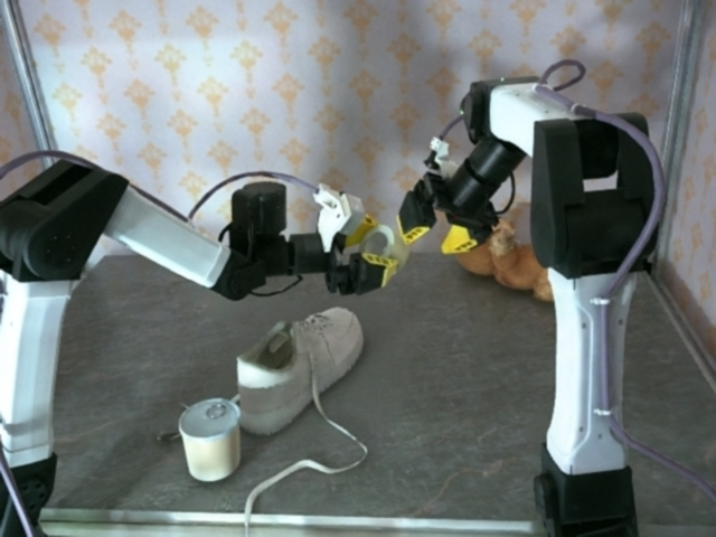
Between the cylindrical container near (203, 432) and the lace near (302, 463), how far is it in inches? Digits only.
5.4
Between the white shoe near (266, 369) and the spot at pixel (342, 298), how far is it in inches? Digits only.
14.8
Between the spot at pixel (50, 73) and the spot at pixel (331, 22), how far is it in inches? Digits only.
21.8
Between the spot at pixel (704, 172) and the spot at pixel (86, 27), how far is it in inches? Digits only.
44.7
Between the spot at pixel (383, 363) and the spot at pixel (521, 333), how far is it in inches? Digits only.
9.4
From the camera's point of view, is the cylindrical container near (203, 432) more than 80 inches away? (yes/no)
No.
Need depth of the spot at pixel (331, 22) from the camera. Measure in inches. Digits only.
48.6
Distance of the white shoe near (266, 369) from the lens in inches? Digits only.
35.8
